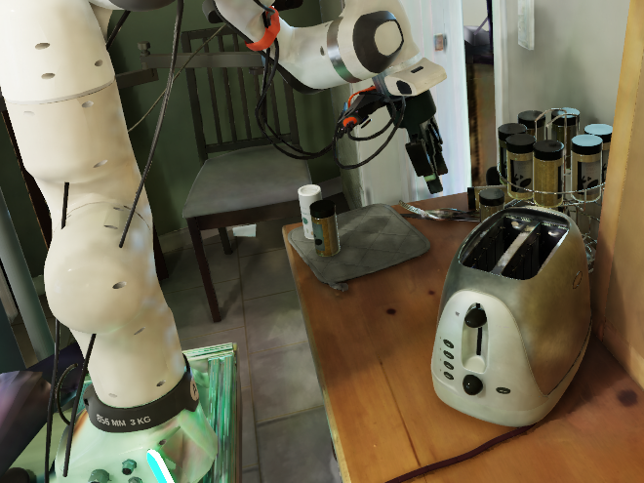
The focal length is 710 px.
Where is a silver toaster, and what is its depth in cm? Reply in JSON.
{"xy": [517, 289], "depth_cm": 80.9}
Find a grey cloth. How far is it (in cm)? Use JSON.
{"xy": [375, 245], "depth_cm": 125.7}
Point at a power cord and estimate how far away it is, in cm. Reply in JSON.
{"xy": [394, 481], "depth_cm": 78.7}
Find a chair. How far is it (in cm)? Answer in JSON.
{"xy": [250, 180], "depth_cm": 249.4}
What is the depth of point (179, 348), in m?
0.890
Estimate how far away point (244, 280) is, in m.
2.800
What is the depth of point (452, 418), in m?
0.876
